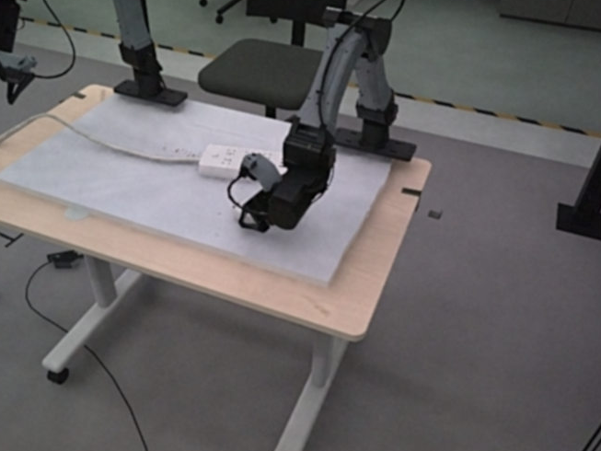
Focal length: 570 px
Measured in 3D, the distance from the white power strip cord seen at (187, 159) to the spot at pixel (13, 216) is 1.3 feet.
From the lens, the white power strip cord seen at (187, 159) is about 4.3 feet away.
The camera sees the spot at pixel (13, 216) at a depth of 3.8 feet.
The range from the camera to the spot at pixel (383, 121) is 4.1 feet.
The spot at pixel (369, 194) has a depth from the camera of 4.1 feet.
In this photo, of the spot at pixel (143, 57) and the spot at pixel (77, 260), the one closer to the camera is the spot at pixel (143, 57).
